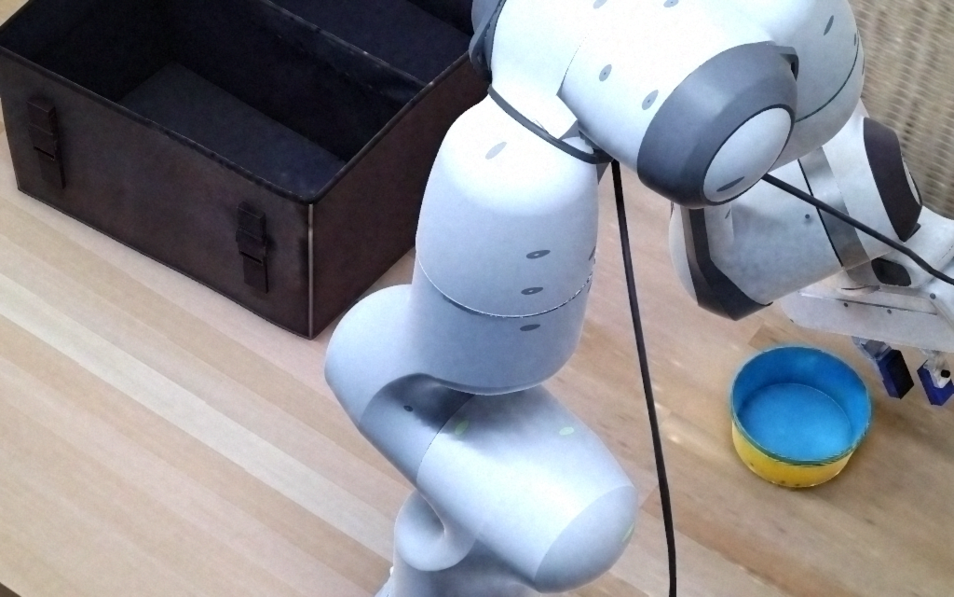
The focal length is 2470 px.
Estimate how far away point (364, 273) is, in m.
2.159
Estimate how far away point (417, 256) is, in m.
1.506
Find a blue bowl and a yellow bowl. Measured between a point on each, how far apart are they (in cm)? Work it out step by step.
Blue bowl: at (798, 416), depth ≈ 210.6 cm
Yellow bowl: at (749, 452), depth ≈ 206.1 cm
Offset across the image ≈ 5.5 cm
Depth offset = 210.6 - 206.1 = 4.5 cm
Total distance = √(offset across the image² + depth offset²) = √(5.5² + 4.5²) = 7.1 cm
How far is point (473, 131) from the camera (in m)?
1.439
